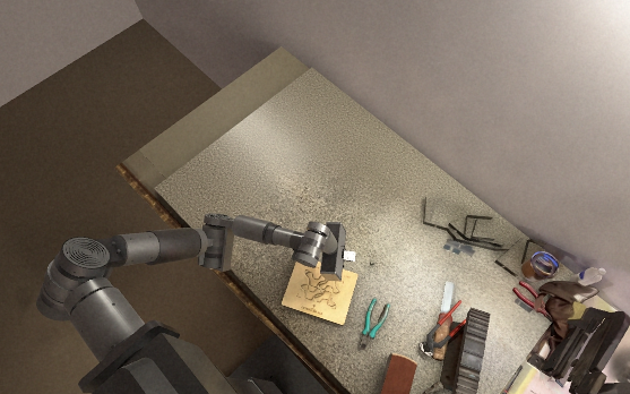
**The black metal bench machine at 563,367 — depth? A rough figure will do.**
1.2 m.

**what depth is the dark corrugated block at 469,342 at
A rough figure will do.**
1.2 m.

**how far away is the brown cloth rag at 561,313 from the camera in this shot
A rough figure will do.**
1.3 m.

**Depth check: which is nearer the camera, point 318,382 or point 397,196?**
Point 397,196.

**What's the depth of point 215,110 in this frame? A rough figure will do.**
1.7 m.

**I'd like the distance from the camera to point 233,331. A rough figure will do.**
2.2 m.

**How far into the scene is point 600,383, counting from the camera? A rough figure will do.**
1.0 m.

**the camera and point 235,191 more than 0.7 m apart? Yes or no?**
Yes.

